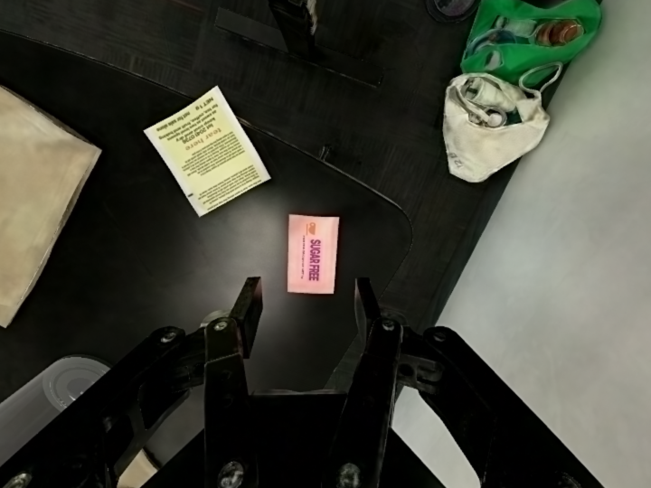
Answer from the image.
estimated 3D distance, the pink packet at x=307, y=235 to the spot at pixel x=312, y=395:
121 millimetres.
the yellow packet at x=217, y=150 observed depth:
177 millimetres.
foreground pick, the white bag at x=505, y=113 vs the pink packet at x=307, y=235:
The pink packet.
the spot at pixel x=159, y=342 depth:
112 millimetres.
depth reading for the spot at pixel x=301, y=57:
913 millimetres.
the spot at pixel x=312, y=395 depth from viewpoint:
96 millimetres.
